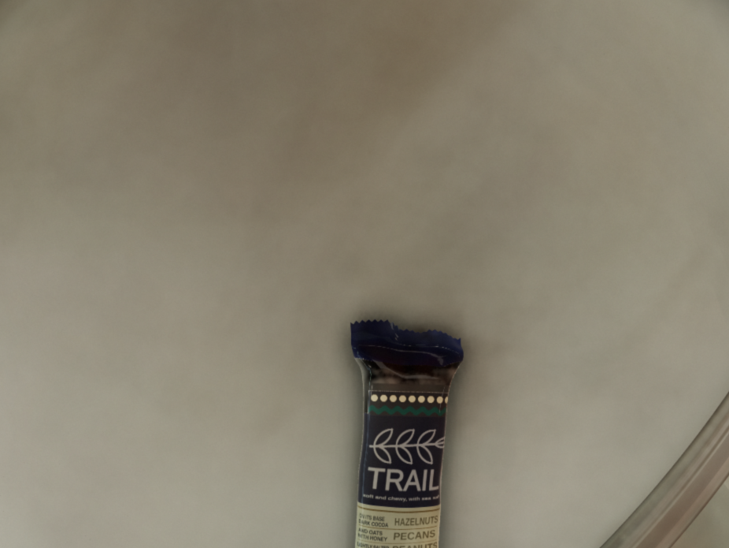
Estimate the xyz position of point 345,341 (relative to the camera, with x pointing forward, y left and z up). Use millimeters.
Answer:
(217, 8, -28)

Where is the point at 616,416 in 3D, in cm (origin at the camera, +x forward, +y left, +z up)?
(21.1, -11.4, -6.6)

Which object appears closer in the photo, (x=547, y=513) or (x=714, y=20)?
(x=547, y=513)

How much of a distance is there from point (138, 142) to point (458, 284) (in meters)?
0.17

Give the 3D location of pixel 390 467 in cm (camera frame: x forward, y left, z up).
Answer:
(19.0, -1.0, -7.4)

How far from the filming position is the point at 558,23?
24.5cm

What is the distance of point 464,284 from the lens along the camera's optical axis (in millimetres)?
221

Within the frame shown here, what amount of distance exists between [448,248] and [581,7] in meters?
0.16

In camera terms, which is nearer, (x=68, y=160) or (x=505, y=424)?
(x=505, y=424)

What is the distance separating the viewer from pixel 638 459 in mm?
207

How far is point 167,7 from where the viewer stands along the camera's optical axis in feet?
0.81

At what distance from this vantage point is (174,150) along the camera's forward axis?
0.23 metres

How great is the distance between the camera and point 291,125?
23.4 cm

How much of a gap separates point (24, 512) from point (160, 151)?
19.5 cm

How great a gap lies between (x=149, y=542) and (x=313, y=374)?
0.11 meters

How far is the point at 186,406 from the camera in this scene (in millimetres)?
212

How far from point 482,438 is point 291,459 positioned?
8.1 cm

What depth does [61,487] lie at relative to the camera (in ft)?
0.67

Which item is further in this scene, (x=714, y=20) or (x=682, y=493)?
(x=714, y=20)

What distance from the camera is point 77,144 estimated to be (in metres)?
0.23

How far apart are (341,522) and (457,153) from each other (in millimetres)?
172
